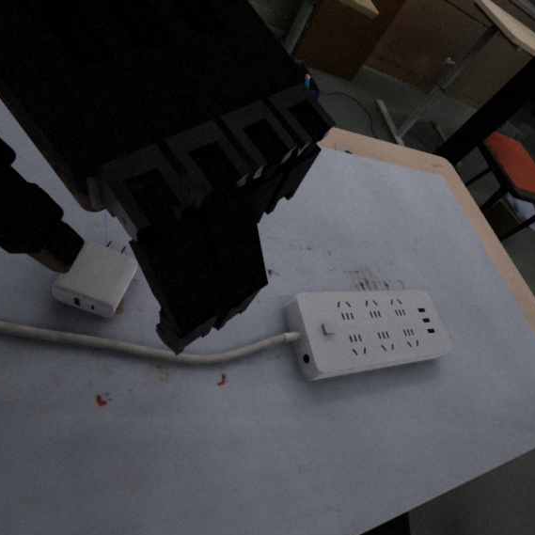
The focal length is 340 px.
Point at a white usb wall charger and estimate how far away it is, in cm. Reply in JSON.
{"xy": [105, 266], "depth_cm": 28.4}
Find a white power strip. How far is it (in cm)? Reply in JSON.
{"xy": [375, 338], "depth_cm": 37.9}
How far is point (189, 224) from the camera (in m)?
0.146
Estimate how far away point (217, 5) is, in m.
0.173
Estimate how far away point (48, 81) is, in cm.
13.0
